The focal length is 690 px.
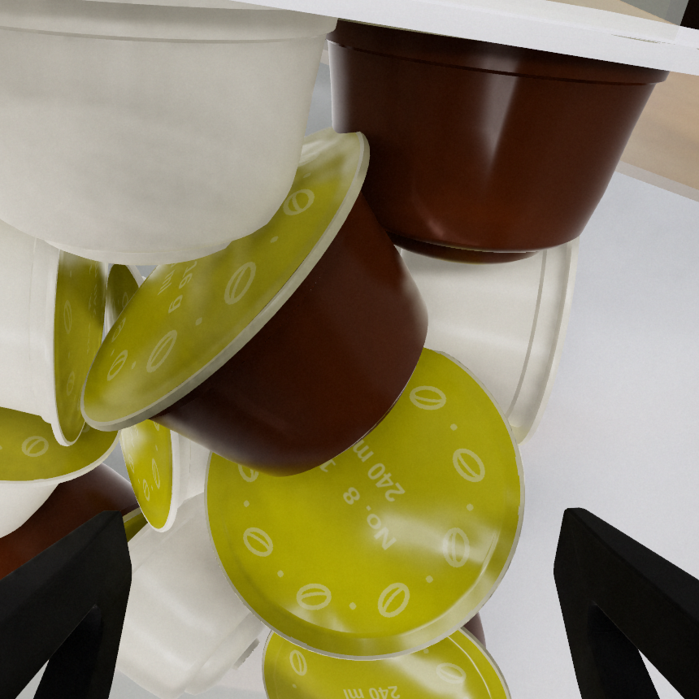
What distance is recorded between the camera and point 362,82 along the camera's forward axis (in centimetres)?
9.1

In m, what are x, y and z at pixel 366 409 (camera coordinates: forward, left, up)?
(0.094, -0.002, -0.008)

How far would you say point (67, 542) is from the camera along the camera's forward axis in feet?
0.307

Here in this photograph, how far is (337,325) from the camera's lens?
87 mm

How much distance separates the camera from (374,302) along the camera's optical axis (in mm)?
91

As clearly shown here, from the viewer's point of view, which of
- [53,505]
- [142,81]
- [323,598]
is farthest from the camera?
[53,505]

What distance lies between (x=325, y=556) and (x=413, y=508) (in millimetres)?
17

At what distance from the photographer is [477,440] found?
0.385ft

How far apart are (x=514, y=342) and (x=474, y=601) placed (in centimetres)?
4.3

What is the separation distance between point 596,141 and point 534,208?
0.011 meters

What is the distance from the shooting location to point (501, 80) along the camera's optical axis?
8.2 cm

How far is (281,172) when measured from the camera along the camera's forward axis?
84mm

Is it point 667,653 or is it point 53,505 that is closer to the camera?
point 667,653

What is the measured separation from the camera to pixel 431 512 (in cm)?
11.4

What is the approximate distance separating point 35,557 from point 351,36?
78mm

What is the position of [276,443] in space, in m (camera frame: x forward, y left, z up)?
(0.093, 0.010, -0.013)

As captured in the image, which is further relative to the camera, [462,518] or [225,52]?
[462,518]
